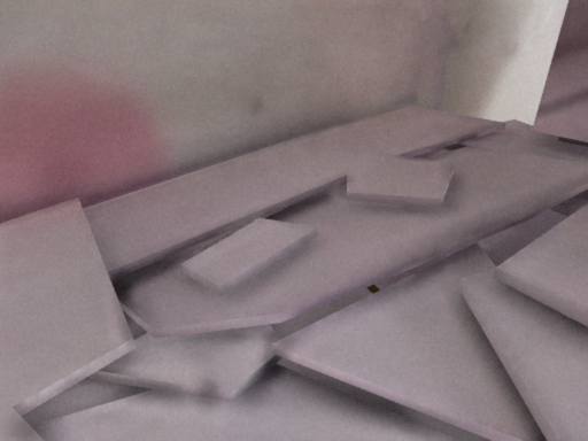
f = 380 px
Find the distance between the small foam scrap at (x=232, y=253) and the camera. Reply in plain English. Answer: The small foam scrap at (x=232, y=253) lies at roughly 11.1 centimetres from the camera.
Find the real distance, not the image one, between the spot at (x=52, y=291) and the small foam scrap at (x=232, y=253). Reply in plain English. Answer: Measured point to point, the spot at (x=52, y=291) and the small foam scrap at (x=232, y=253) are 4.7 centimetres apart.
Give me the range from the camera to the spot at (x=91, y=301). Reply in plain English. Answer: In camera coordinates, the spot at (x=91, y=301) has a depth of 9.3 centimetres.
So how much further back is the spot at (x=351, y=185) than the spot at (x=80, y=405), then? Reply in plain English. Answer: The spot at (x=351, y=185) is farther from the camera than the spot at (x=80, y=405) by 5.9 centimetres.
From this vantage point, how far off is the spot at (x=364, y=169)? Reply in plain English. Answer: By my estimate, the spot at (x=364, y=169) is 15.7 centimetres from the camera.
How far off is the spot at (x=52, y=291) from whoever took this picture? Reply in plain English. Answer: From the viewpoint of this photo, the spot at (x=52, y=291) is 9.5 centimetres away.
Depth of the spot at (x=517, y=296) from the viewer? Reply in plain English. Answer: The camera's distance to the spot at (x=517, y=296) comes out to 9.3 centimetres.
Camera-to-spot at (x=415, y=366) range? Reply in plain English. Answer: The range from the camera to the spot at (x=415, y=366) is 8.3 centimetres.
